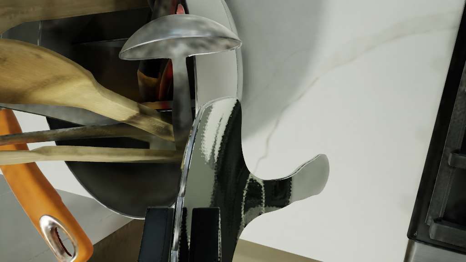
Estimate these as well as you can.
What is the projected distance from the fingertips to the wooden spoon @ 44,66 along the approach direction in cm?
14.8 cm
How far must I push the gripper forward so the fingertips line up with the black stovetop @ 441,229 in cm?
21.2 cm
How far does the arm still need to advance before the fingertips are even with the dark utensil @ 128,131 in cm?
24.0 cm
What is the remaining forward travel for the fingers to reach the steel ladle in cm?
14.5 cm
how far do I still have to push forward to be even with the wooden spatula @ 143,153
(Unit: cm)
23.5 cm
